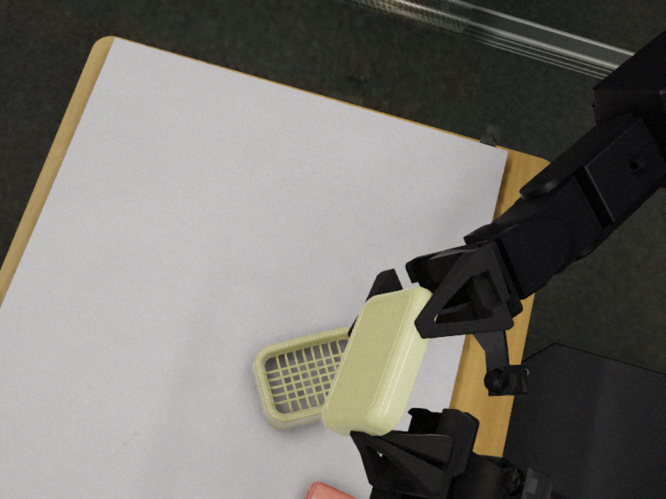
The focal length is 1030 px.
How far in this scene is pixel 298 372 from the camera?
111.6 cm

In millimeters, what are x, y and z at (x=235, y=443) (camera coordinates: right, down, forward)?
(-104, 207, 1096)

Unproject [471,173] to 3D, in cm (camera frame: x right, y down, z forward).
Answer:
(16.7, -9.2, 124.8)

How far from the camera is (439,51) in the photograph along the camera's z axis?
208.3 cm

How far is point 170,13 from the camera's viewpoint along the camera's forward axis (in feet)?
6.73

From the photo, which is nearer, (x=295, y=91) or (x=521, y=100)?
(x=295, y=91)

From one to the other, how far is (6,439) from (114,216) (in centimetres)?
27.4

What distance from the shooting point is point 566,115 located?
2.06 m

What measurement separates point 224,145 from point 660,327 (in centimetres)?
103.6

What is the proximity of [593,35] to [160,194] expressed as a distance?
1.26 meters

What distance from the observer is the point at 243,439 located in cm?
109.9

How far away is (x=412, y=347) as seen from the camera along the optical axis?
2.514 ft

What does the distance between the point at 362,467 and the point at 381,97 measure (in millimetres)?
1072

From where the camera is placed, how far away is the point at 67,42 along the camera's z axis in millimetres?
2001

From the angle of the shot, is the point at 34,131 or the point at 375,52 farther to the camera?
the point at 375,52

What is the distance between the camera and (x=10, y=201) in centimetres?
186.6

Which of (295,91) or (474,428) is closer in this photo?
(474,428)
